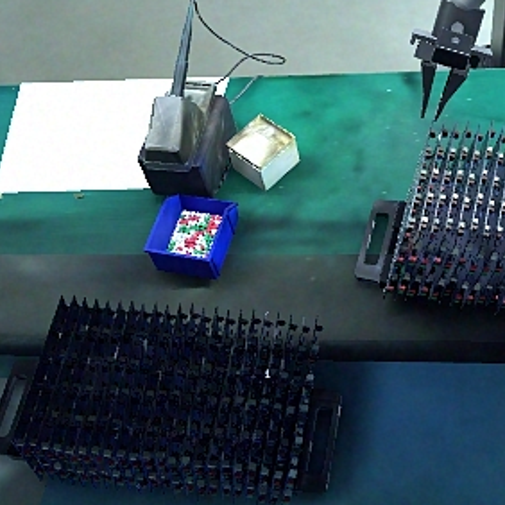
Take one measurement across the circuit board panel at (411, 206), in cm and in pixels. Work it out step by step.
Real size ≈ 23.3 cm
Opposite edges: (389, 293), (432, 130)
Size in pixels = sqrt((432 - 389)^2 + (293 - 130)^2) = 169 px
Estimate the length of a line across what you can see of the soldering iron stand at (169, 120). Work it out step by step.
Real size ≈ 8.2 cm
Opposite edges: (150, 114), (201, 131)
Size in pixels = sqrt((201 - 150)^2 + (131 - 114)^2) = 54 px
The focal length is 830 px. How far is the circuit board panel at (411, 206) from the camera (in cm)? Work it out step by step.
Distance = focal length * real size / size in pixels = 830 * 23.3 / 169 = 114.4 cm
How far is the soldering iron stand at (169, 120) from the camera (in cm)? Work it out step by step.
Distance = focal length * real size / size in pixels = 830 * 8.2 / 54 = 126.0 cm
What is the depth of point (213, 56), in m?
2.534
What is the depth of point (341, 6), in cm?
257.3
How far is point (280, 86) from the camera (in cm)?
144.8
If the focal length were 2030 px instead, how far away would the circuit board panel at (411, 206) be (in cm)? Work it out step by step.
Distance = focal length * real size / size in pixels = 2030 * 23.3 / 169 = 279.9 cm
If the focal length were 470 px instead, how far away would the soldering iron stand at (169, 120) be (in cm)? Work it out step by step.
Distance = focal length * real size / size in pixels = 470 * 8.2 / 54 = 71.4 cm
